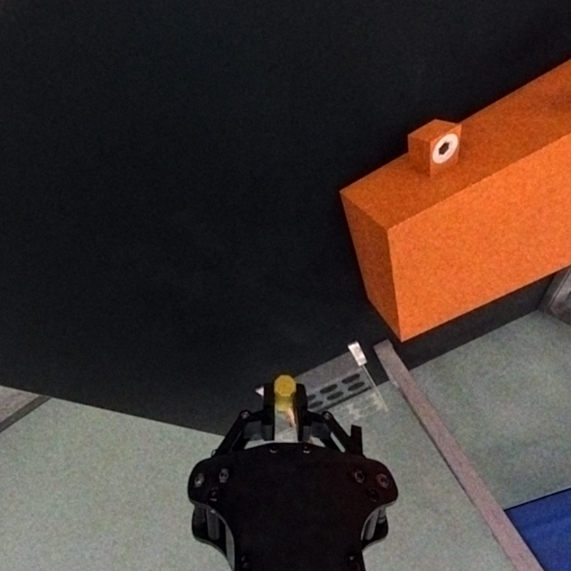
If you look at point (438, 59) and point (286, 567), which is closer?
point (286, 567)

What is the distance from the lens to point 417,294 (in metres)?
0.196

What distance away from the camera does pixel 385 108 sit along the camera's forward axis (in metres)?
0.164

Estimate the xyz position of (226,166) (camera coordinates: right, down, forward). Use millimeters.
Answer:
(-40, -78, 158)

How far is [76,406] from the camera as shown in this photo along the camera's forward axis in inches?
41.23

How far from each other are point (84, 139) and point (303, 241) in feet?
0.519

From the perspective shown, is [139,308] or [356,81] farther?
[139,308]

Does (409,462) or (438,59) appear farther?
(409,462)

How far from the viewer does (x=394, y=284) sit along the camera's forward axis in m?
0.179

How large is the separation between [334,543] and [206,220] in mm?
185

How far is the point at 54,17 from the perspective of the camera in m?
0.102

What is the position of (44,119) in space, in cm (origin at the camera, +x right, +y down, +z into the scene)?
(-12.5, -8.5, 12.0)

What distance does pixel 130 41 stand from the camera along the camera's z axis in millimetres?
113

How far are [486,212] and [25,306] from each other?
13.27 inches

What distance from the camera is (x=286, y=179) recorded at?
175 millimetres

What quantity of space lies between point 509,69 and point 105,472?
1.189 metres

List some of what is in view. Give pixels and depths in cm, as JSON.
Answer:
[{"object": "clear test tube rack", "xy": [312, 377], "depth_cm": 36.0}, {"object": "case", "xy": [477, 232], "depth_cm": 16.7}]

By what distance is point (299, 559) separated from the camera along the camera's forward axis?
7.7 centimetres
